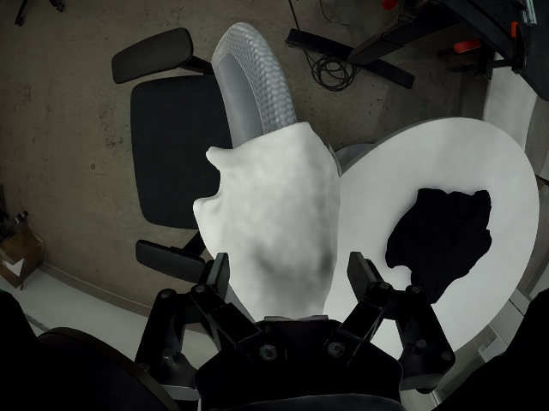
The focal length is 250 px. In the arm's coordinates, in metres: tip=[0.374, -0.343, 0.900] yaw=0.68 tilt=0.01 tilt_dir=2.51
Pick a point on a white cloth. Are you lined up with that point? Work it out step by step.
White cloth: at (247, 220)
Where the gripper would land: (277, 136)
Gap right in the picture ≈ -0.031 m
Gap up in the picture ≈ 0.022 m, ignoring height (the point only appears below the landing spot because of the viewpoint)
Picture right, in the arm's axes = (cos(yaw), sin(yaw)) = (cos(0.68), sin(0.68)) = (0.778, 0.629)
Picture up, in the arm's axes = (-sin(yaw), cos(yaw)) = (-0.629, 0.778)
Move = gap right * picture right + gap up * picture up = -0.031 * (0.778, 0.629) + 0.022 * (-0.629, 0.778) = (-0.038, -0.002) m
New position = tip + move = (0.374, -0.343) + (-0.038, -0.002) = (0.336, -0.345) m
Length of the move = sqrt((-0.038)^2 + (-0.002)^2) = 0.038 m
Lined up (within 0.02 m)? 0.038 >= 0.02, so no
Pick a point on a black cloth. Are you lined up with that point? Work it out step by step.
Black cloth: at (429, 248)
Where the gripper would land: (277, 136)
Gap right in the picture ≈ 0.290 m
Gap up in the picture ≈ -0.125 m
Picture right, in the arm's axes = (cos(yaw), sin(yaw)) = (cos(0.68), sin(0.68)) = (0.778, 0.629)
Picture up, in the arm's axes = (-sin(yaw), cos(yaw)) = (-0.629, 0.778)
Move = gap right * picture right + gap up * picture up = 0.290 * (0.778, 0.629) + (-0.125) * (-0.629, 0.778) = (0.304, 0.085) m
New position = tip + move = (0.374, -0.343) + (0.304, 0.085) = (0.678, -0.258) m
Length of the move = sqrt(0.304^2 + 0.085^2) = 0.316 m
Lined up (within 0.02 m)? 0.316 >= 0.02, so no
